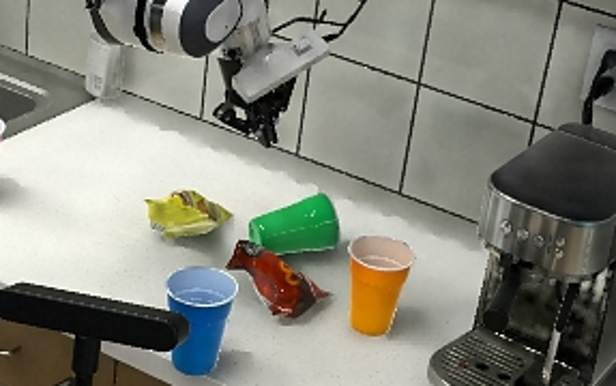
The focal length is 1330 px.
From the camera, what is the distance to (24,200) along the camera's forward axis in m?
2.047

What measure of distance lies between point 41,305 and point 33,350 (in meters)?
0.759

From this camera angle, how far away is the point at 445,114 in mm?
2118

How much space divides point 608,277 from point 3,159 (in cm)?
100.8

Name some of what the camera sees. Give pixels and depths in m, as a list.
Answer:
- red snack bag [258, 264]: 1.823 m
- orange plastic cup [383, 286]: 1.777 m
- green plastic cup [288, 230]: 1.957 m

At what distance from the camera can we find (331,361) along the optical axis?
1.766 metres

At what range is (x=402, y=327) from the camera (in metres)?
1.861

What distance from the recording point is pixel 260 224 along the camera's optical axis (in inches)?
76.97

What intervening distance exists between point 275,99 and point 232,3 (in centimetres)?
25.2

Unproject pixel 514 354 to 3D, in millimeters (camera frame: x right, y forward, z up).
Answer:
(272, 1750, -213)

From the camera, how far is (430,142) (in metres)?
2.150

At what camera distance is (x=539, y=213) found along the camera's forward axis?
1.566 m

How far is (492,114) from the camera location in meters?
2.074

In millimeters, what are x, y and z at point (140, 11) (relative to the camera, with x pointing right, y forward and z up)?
(-203, 1611, 220)
